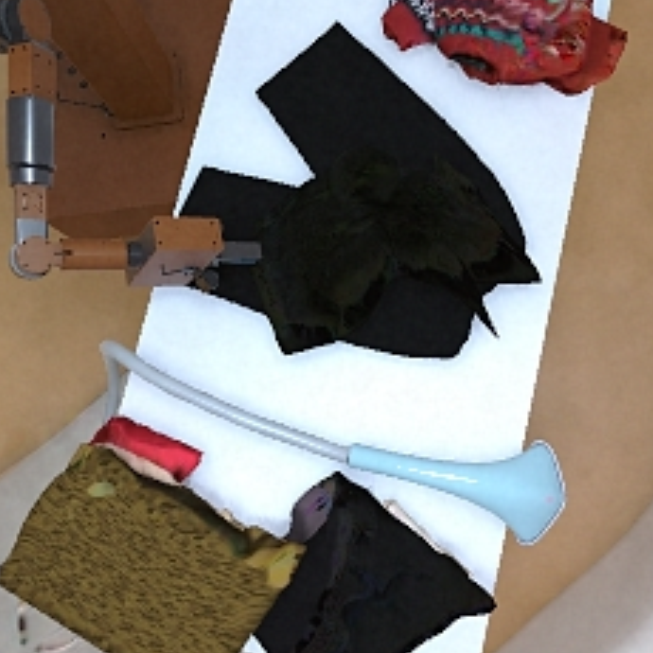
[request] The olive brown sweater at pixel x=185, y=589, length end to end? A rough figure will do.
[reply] 33 centimetres.
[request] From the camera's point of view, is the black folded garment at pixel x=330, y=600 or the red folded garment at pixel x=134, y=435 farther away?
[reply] The red folded garment.
